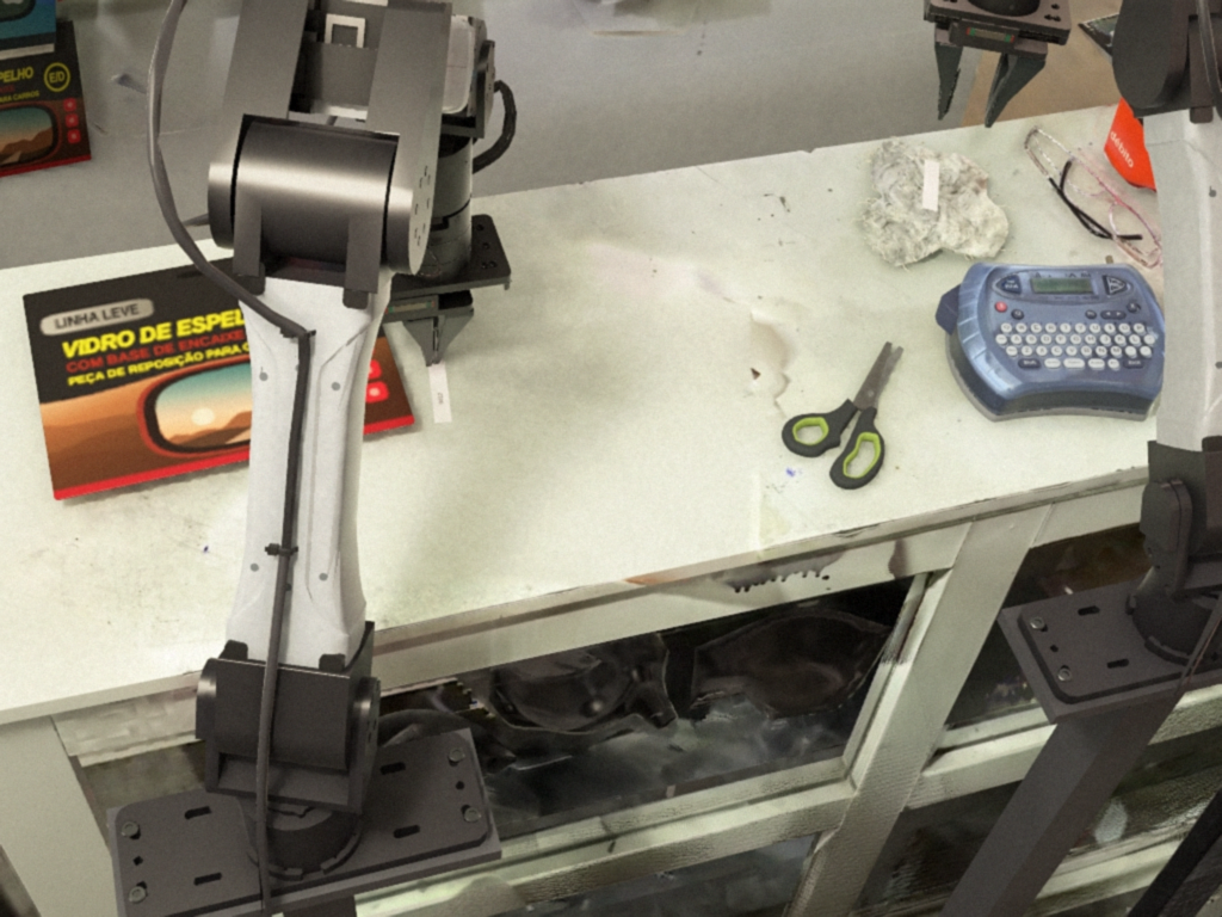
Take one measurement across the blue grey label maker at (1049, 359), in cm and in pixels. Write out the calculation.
Real span: about 11.3 cm
Endpoints: (1049, 265), (1050, 415)
Span in pixels = sqrt((1050 - 1049)^2 + (415 - 265)^2) = 150 px
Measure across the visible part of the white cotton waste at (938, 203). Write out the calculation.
Real span: about 10.6 cm
Endpoints: (866, 203), (994, 203)
Span in pixels = 994 - 866 = 128 px
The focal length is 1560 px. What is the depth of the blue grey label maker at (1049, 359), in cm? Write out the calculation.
Distance from the camera = focal length * real span / span in pixels = 1560 * 11.3 / 150 = 117.5 cm
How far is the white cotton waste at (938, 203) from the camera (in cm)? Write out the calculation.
Distance from the camera = focal length * real span / span in pixels = 1560 * 10.6 / 128 = 129.2 cm
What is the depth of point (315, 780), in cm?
81.2
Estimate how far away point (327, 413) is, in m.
0.724
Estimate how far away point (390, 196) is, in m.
0.682
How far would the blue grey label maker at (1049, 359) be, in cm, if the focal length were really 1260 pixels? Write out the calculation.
Distance from the camera = focal length * real span / span in pixels = 1260 * 11.3 / 150 = 94.9 cm
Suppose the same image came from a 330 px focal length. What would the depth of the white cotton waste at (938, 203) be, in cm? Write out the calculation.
Distance from the camera = focal length * real span / span in pixels = 330 * 10.6 / 128 = 27.3 cm
